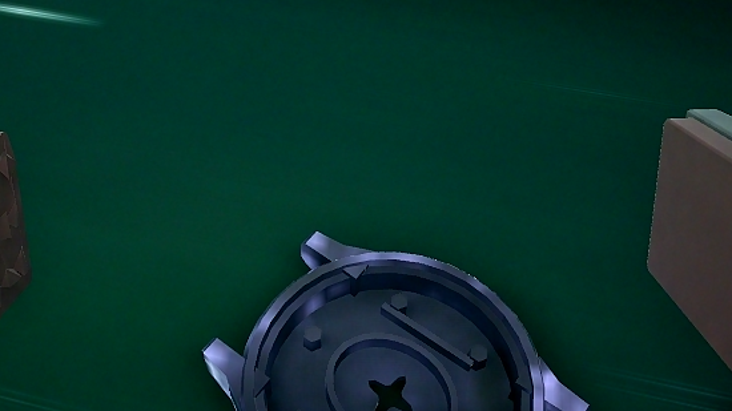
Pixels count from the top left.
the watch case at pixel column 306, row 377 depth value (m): 0.131
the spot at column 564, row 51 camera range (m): 0.182
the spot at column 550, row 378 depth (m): 0.126
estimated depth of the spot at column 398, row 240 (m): 0.153
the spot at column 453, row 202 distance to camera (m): 0.158
